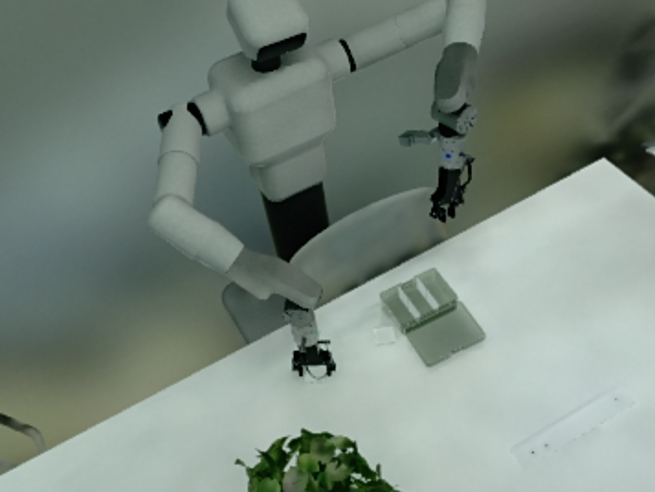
Please tell me the depth of the translucent plastic box at [444, 335] as seen from the camera. Give it in centimetres. -> 201
how far away is pixel [274, 4] from the camera in this shot
Give it in centimetres. -> 181
From the camera's viewpoint, is pixel [443, 123] closer in than pixel [377, 246]? (Y/N) -> Y
What is the true 3D distance from pixel [443, 123] to the translucent plastic box at [444, 335]? Give it in centimetres. -> 51
Guess how far pixel [327, 112] is from the lens. Give it in centimetres. -> 206
Range to pixel [393, 212]? Give it in centimetres. -> 217
How far off is pixel [349, 232] from whoever took this picture? Give it in centimetres. -> 215
What depth does the camera see pixel [433, 246] at? Give it in centimetres. -> 226
